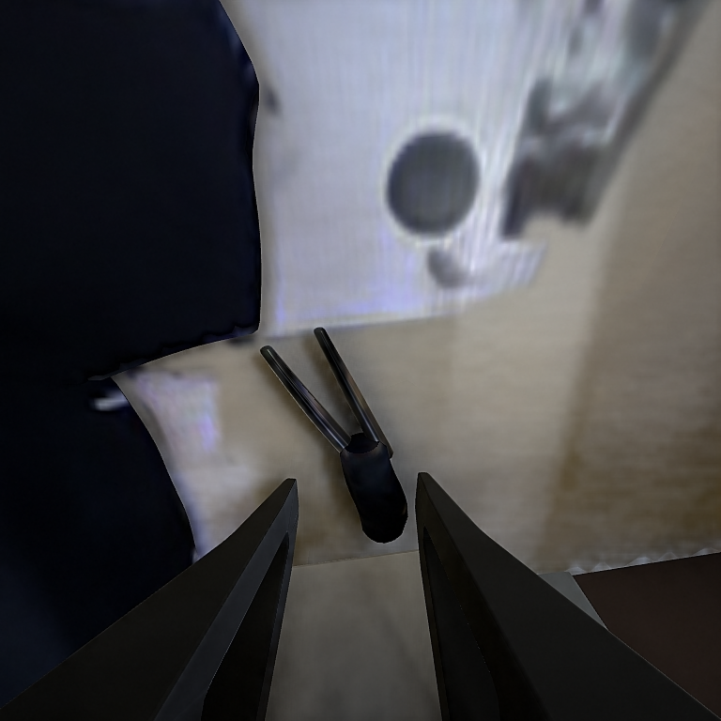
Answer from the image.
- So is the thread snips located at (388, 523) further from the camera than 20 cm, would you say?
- Nope.
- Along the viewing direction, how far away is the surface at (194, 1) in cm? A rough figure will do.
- 7 cm.
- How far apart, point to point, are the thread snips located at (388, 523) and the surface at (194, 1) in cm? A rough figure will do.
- 13 cm.
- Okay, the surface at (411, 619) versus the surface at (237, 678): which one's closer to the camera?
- The surface at (237, 678).
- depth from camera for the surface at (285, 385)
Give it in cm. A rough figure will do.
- 10 cm.
